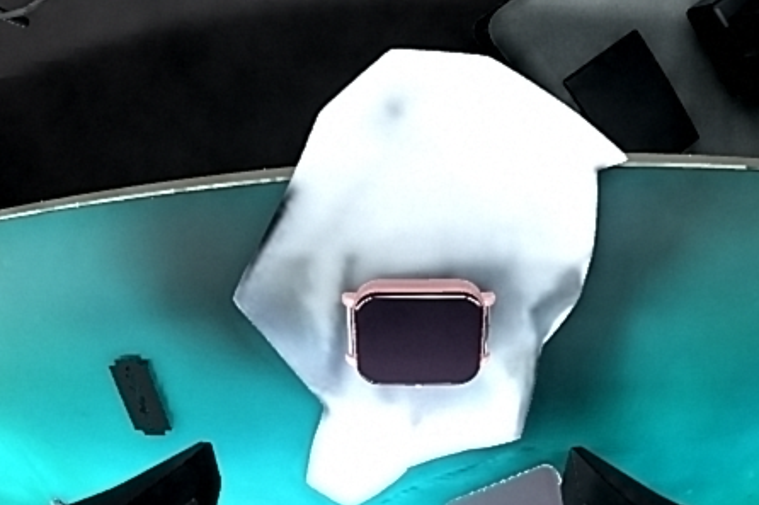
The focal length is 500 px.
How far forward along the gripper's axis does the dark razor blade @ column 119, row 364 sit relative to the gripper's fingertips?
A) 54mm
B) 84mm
B
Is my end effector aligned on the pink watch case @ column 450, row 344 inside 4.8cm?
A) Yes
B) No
A
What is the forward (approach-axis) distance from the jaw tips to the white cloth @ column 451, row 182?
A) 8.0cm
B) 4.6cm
A
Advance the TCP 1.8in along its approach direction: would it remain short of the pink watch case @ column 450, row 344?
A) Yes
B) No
A
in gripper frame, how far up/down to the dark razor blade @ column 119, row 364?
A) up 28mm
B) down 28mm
B
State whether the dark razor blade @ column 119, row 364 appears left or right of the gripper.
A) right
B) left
B
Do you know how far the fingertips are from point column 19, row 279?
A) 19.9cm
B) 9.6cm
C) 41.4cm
A
